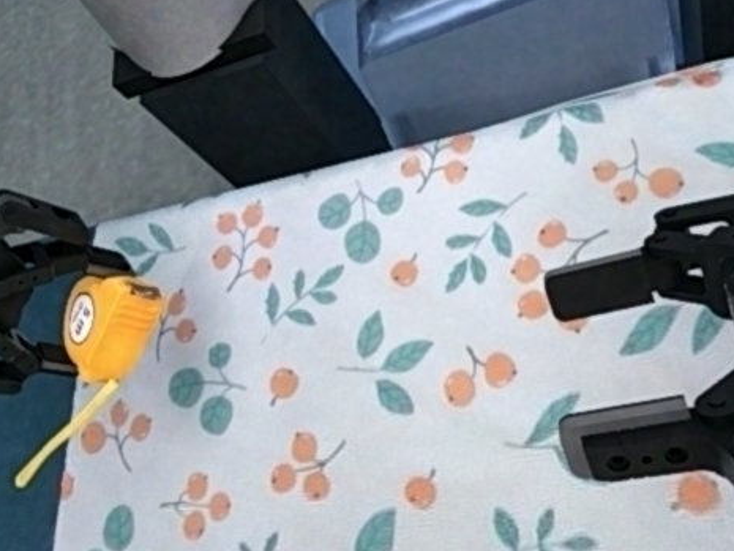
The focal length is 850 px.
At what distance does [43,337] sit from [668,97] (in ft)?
1.844

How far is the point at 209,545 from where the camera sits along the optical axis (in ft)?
2.104

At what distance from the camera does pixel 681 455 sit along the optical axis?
0.895ft

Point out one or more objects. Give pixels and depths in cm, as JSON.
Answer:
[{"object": "yellow tape measure", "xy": [114, 316], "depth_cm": 52.2}]

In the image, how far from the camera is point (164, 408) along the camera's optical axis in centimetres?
69.8

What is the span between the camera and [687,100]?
2.078 ft

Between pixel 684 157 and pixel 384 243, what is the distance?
0.214 m

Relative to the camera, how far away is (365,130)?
107.4 cm

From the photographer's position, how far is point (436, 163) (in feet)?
2.249

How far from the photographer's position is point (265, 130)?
900 mm

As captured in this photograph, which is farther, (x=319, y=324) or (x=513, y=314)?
(x=319, y=324)

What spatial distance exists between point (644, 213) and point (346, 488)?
11.03 inches

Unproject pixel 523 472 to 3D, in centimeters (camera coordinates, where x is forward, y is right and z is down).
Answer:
(58.5, 9.8, 13.0)

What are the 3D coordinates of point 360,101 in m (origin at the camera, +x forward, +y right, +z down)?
(1.079, -0.013, -0.218)

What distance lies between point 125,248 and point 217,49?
0.205 m

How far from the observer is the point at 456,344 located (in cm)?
63.0

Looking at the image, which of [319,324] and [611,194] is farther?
[319,324]
